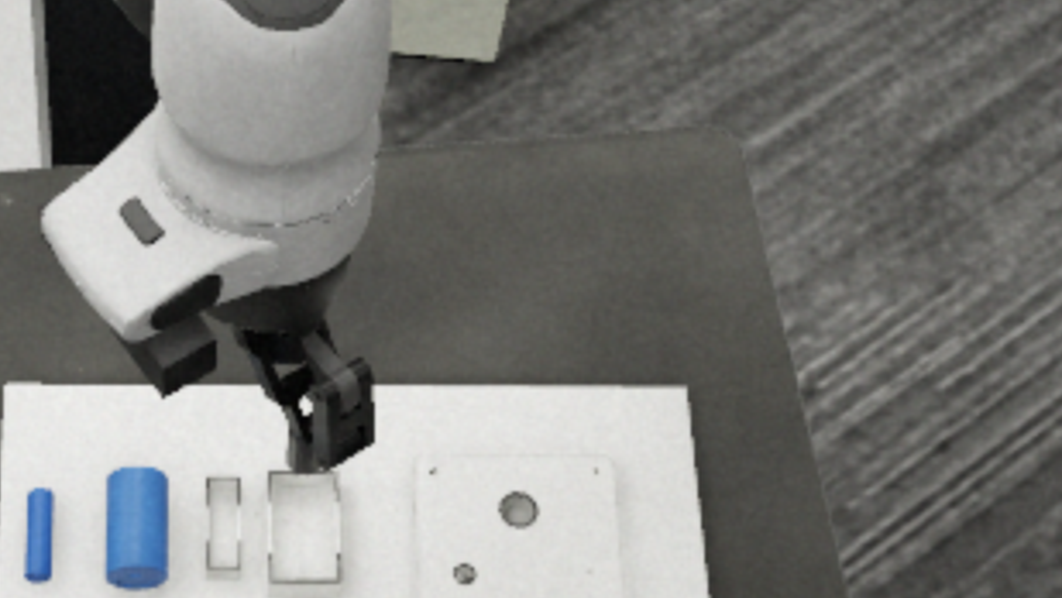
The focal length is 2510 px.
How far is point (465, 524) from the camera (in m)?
1.370
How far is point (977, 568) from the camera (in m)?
2.252
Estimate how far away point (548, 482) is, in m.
1.389
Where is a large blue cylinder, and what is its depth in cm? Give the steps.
Position in the image: (128, 558)
Opposite edges: (135, 467), (135, 590)
Apparent size = 590 - 467 = 123 px
Real size: about 6.5 cm
Distance = focal length * real size / apparent size = 2510 * 6.5 / 123 = 132.6 cm
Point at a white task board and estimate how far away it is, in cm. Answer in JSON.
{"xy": [510, 582], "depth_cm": 135.7}
